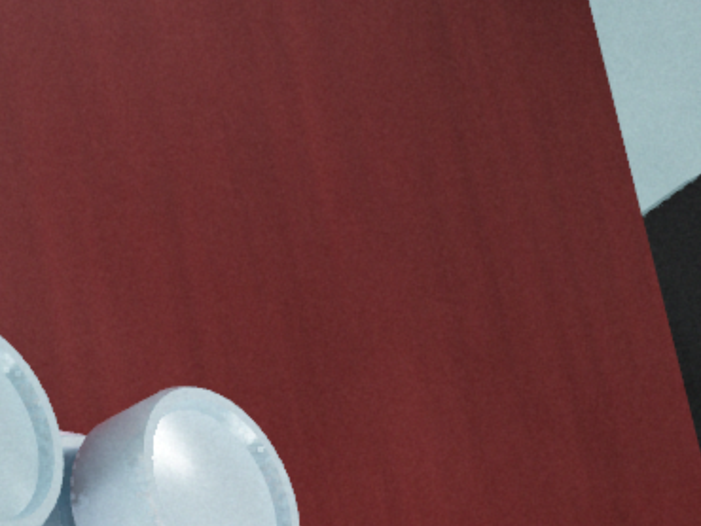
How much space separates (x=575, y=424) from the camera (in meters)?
0.80

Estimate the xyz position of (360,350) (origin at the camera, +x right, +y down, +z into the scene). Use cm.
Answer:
(0.2, 1.4, 75.7)

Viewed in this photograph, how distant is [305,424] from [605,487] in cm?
7.7

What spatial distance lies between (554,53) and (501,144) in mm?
32

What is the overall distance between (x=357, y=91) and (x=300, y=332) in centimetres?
5.7

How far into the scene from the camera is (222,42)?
0.76 meters

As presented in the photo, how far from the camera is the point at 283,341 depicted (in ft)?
2.43

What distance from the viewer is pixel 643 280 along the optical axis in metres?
0.83

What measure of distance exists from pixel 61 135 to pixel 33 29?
0.71 inches

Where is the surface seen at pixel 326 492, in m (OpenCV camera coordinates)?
(-0.004, 0.036, 0.735)

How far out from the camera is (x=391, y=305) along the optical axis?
0.77 meters

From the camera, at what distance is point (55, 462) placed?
0.56m

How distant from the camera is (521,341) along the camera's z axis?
31.25 inches

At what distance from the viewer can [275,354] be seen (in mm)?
739

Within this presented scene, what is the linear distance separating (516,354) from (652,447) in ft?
0.12

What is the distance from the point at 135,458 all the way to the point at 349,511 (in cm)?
17.2

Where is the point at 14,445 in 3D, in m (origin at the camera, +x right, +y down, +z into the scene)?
(-0.039, 0.021, 0.552)

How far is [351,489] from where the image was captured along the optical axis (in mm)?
740
